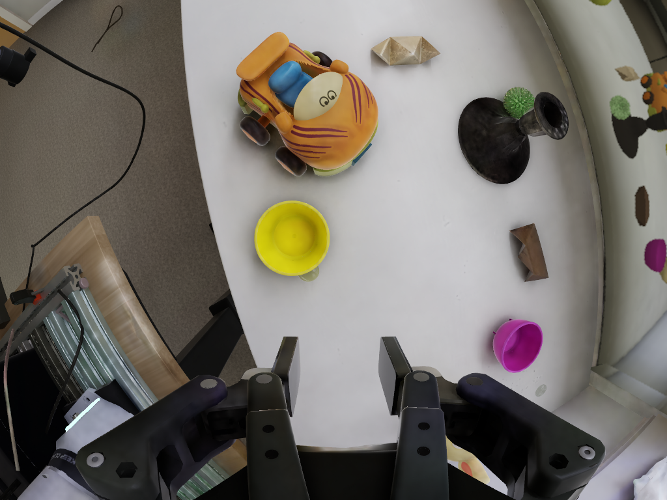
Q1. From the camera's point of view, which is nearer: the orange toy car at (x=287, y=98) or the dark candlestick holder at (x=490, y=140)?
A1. The orange toy car.

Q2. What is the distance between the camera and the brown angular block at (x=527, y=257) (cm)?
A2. The brown angular block at (x=527, y=257) sits about 25.2 centimetres away.

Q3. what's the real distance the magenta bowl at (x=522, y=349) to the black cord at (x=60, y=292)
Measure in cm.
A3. Approximately 57.9 centimetres.

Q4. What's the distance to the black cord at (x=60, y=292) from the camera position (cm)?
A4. It's 25.8 centimetres away.

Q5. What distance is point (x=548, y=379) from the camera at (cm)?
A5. I'd say 29.6 centimetres.

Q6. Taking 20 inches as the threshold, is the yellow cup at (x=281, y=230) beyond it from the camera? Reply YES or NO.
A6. NO

